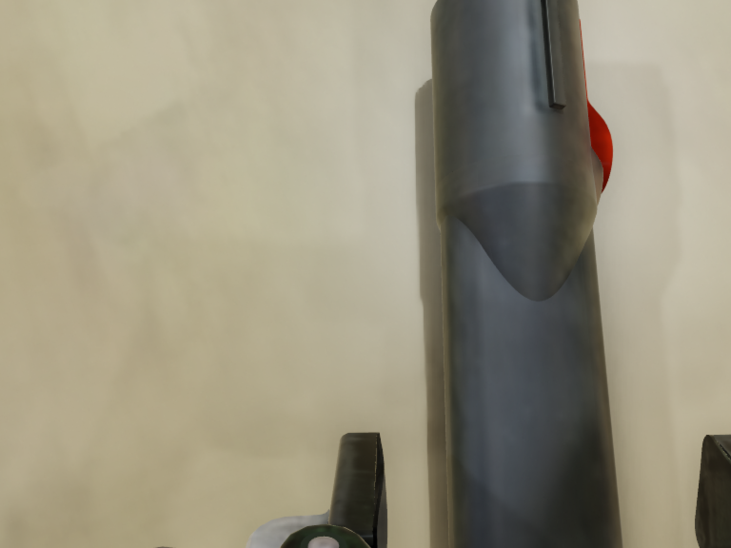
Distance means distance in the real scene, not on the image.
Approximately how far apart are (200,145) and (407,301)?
2.54 inches

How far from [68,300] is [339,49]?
91 mm

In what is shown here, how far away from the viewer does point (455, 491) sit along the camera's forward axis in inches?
6.69

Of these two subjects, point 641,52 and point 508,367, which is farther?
point 641,52

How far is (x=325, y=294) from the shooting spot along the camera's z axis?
0.681ft

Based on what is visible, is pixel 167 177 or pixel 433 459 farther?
pixel 167 177

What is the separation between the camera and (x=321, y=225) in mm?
214

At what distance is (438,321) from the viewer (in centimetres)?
20.5

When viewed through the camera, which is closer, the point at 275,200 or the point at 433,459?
the point at 433,459

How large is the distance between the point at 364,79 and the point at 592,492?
11.6 cm

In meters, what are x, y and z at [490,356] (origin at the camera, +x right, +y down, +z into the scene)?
(0.024, 0.016, 0.175)

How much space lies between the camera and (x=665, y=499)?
0.621 feet

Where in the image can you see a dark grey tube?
[512, 203]

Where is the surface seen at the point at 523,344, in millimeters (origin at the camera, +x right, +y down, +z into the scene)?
(31, 14, 176)

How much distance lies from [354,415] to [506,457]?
4.1 centimetres

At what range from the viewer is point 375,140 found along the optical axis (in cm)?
22.2

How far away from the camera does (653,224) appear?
0.21 m

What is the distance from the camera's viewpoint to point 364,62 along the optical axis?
9.09 inches
